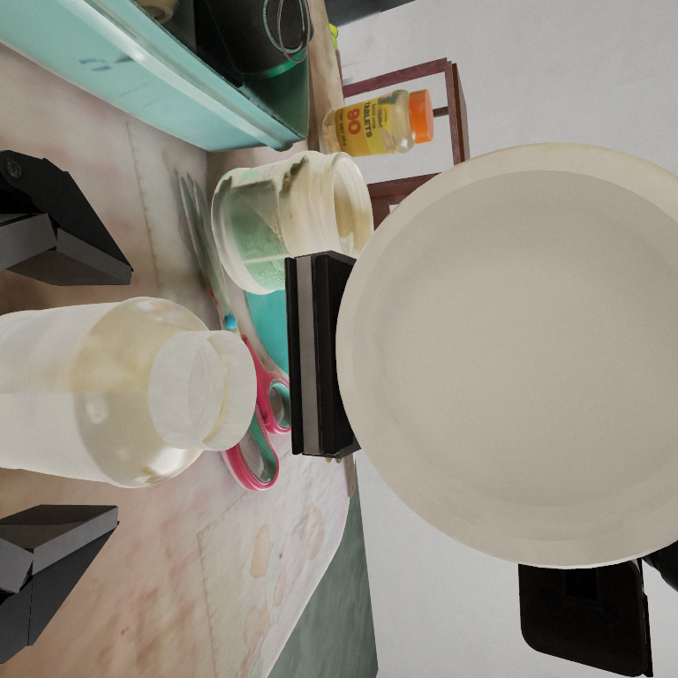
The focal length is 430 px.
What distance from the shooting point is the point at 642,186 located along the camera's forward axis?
3.9 centimetres

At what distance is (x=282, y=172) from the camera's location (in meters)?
0.261

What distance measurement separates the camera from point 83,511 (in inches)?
5.17

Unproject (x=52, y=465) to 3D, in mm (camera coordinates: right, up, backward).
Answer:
(-86, -38, -129)

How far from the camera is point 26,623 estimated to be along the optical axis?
0.328 ft

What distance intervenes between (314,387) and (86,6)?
0.530ft

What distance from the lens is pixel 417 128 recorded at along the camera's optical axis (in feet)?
1.384

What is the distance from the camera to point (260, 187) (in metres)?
0.265

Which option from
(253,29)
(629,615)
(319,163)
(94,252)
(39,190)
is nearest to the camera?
(39,190)

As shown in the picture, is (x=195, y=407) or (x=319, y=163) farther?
(x=319, y=163)

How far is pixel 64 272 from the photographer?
0.427ft

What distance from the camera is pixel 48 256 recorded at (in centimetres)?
11.4

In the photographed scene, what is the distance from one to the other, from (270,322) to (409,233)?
289mm

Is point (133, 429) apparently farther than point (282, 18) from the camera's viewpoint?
No

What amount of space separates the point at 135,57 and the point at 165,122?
0.066 meters

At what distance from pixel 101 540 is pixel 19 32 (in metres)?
0.180

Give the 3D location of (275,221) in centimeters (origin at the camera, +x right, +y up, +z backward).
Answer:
(-3.8, 7.1, -25.9)

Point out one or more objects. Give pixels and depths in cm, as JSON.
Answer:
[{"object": "pink handled scissors", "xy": [259, 419], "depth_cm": 29.5}, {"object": "translucent bottle", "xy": [83, 405], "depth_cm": 11.2}]
